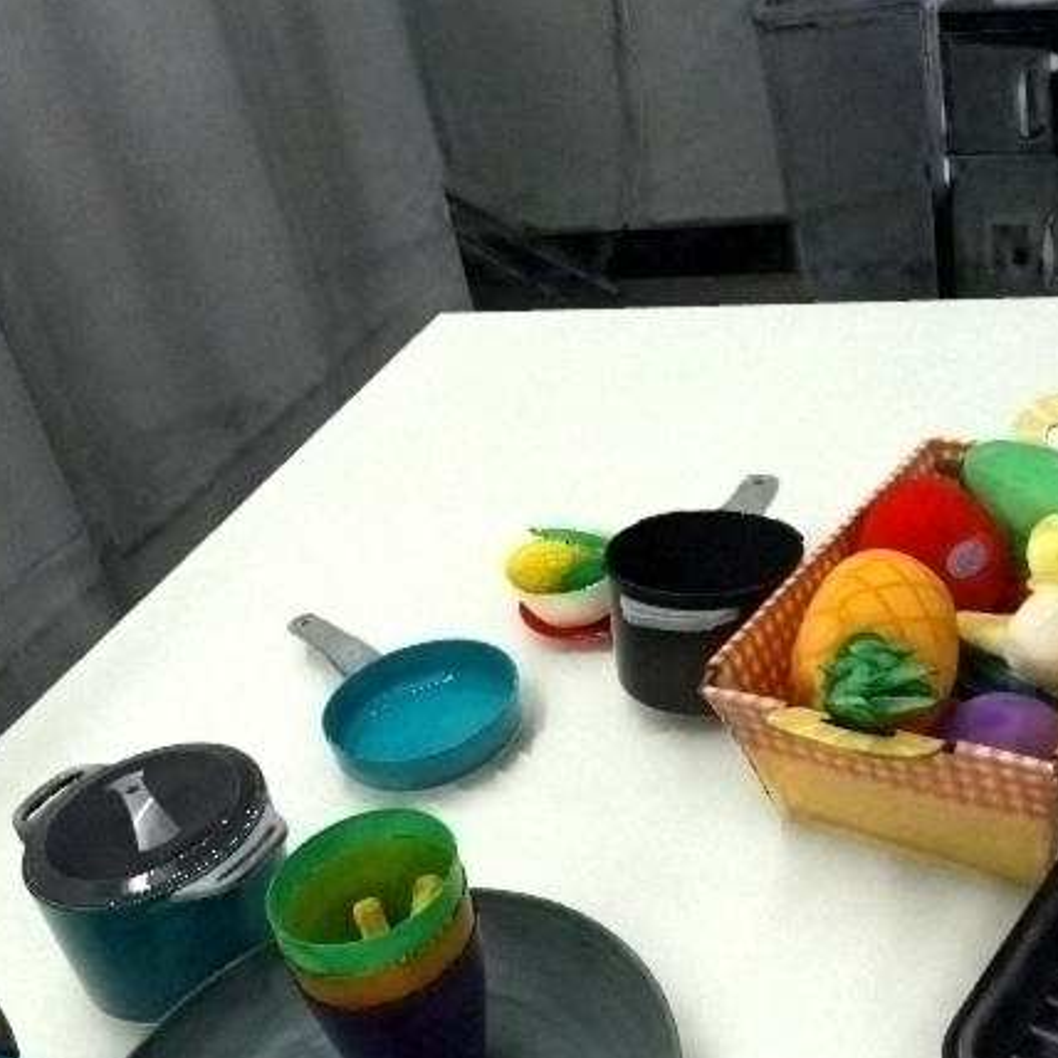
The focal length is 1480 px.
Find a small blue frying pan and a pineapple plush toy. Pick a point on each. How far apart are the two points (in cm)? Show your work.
Small blue frying pan: at (396, 737), depth: about 86.4 cm
Pineapple plush toy: at (888, 599), depth: about 70.2 cm
Gap in the image plane: about 28.5 cm
Depth gap = 86.4 - 70.2 = 16.2 cm
Straight-line distance = sqrt(gap in the image plane^2 + depth gap^2) = sqrt(28.5^2 + 16.2^2) = 32.8 cm
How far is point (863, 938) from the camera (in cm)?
68.4
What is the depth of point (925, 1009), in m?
0.643
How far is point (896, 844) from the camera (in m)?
0.721
